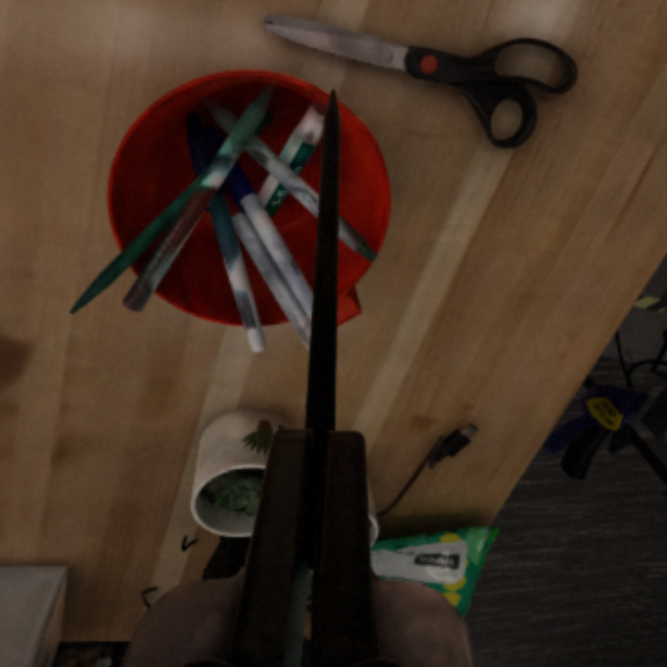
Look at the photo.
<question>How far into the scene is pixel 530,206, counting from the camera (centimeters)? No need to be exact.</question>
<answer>Depth: 34 centimeters.</answer>
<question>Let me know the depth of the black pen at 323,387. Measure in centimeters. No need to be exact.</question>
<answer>I'd say 11 centimeters.</answer>
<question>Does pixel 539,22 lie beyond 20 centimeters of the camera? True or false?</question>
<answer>true</answer>
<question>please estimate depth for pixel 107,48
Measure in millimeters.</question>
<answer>The depth is 242 millimeters.</answer>
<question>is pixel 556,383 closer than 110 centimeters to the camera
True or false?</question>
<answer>true</answer>
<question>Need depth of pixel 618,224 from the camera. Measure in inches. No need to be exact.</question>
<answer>Looks like 14 inches.</answer>
